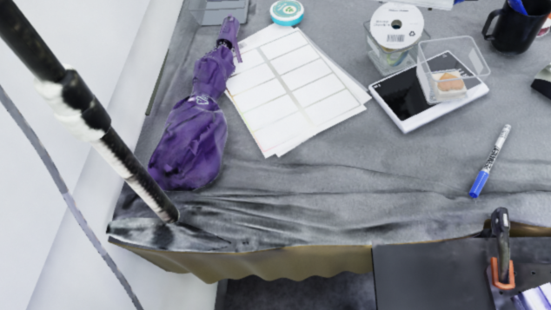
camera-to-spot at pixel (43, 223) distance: 465 mm
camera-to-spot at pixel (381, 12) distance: 678 mm
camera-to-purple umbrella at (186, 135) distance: 592 mm
